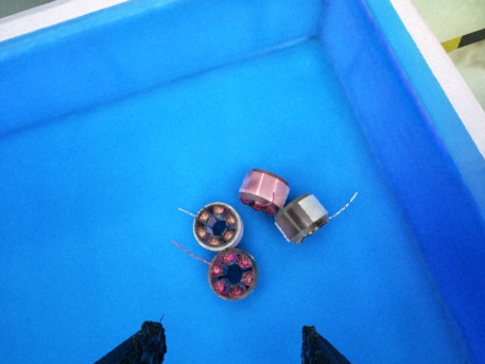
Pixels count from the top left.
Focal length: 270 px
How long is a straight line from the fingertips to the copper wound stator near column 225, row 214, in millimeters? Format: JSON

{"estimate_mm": 126}

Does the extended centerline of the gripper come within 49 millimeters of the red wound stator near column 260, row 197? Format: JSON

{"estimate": true}

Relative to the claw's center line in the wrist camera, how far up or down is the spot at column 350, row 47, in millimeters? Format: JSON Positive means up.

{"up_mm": 124}

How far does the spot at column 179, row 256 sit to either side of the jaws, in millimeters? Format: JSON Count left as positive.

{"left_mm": 50}

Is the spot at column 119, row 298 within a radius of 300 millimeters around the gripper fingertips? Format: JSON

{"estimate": true}

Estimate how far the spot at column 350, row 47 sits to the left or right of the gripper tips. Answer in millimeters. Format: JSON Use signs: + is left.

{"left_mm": -88}

